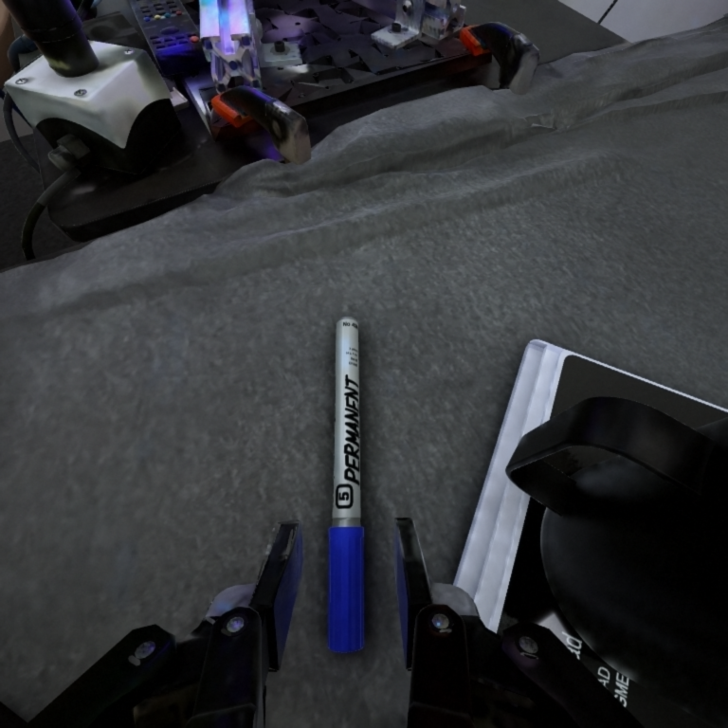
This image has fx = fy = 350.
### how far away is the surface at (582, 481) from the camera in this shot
13.4 cm

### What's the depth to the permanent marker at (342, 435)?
17.9 cm

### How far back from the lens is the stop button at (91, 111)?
24.0 cm

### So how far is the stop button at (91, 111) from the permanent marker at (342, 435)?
28.2 cm

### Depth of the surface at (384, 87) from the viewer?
33.4 cm

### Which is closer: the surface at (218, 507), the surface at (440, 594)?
the surface at (440, 594)

